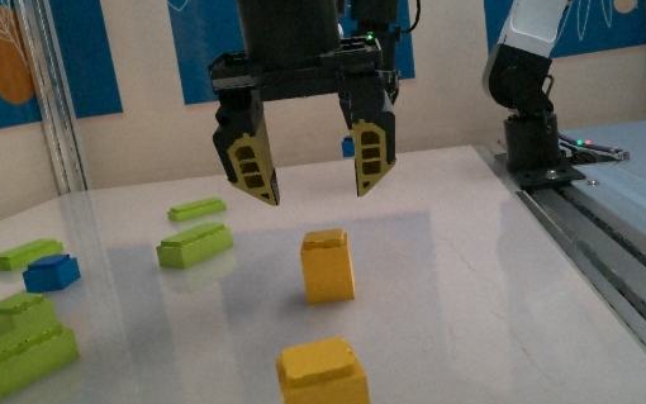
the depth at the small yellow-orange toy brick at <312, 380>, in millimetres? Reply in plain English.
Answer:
That's 226mm.
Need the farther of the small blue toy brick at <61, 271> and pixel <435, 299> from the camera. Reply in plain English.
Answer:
The small blue toy brick at <61, 271>.
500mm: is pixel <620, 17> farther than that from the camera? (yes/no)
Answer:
yes
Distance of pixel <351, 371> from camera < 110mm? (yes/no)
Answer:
no
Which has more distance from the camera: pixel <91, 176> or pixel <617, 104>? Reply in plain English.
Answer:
That would be pixel <91, 176>.
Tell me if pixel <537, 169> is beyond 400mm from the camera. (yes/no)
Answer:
yes
